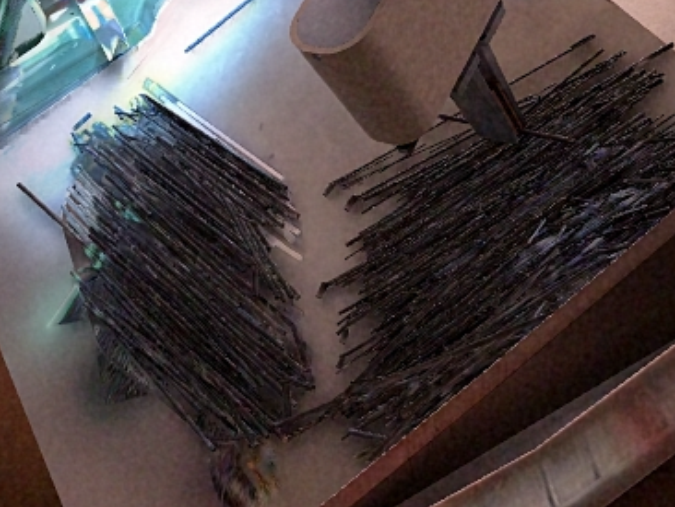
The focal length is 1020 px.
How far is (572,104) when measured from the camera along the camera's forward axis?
0.66 meters

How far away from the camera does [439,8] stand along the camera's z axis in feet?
1.66

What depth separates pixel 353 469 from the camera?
0.61m

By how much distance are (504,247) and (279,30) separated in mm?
274

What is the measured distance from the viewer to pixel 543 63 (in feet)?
2.26

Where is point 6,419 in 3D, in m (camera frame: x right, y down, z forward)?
(-0.387, 0.192, 1.199)

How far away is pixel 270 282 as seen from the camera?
64.6 cm

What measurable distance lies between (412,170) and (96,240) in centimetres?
23.3

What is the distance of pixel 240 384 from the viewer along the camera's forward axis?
0.65 m

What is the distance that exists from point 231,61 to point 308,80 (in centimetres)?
7.3

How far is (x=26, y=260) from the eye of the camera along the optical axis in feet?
2.50

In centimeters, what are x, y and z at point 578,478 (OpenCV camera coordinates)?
(10.3, 9.5, 45.6)

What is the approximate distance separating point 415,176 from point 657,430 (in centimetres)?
27.0

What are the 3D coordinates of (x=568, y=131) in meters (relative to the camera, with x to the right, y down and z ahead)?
(0.144, -0.077, 0.642)

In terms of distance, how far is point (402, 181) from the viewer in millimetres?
679

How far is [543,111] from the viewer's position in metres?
0.66
